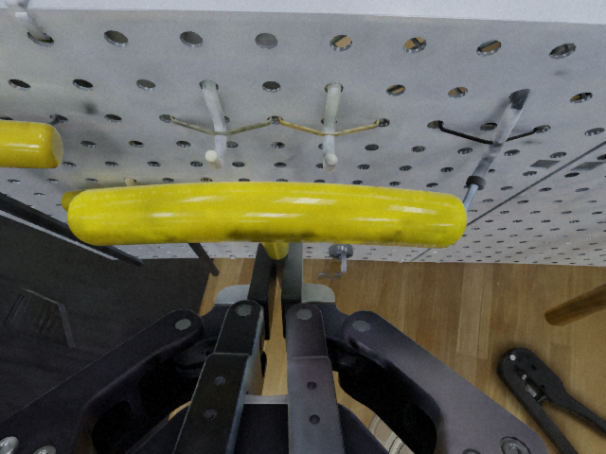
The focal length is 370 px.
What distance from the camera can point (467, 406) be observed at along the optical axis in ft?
0.296

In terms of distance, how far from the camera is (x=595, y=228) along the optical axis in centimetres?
34.3

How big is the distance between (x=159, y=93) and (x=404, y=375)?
0.141 metres

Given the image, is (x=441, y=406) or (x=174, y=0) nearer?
(x=441, y=406)

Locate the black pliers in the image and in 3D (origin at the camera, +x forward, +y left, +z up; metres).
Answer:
(526,390), at (0.458, -0.278, -0.203)

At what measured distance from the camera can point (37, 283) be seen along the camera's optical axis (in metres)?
1.222

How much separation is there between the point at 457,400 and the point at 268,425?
47mm

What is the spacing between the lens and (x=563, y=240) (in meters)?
0.388

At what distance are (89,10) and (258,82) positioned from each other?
0.195 ft

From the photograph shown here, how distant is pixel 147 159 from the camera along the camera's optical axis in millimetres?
217

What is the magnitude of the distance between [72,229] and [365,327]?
0.283 ft

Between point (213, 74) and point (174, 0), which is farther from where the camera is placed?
point (213, 74)

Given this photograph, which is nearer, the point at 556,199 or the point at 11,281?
the point at 556,199

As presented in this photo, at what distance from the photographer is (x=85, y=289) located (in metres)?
1.219

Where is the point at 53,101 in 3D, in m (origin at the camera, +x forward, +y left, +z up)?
(0.160, 0.108, 0.054)

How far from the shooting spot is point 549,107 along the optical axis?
159 mm

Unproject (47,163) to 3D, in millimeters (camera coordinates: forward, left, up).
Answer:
(148, 102, 26)

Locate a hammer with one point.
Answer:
(597, 294)

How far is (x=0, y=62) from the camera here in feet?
0.446
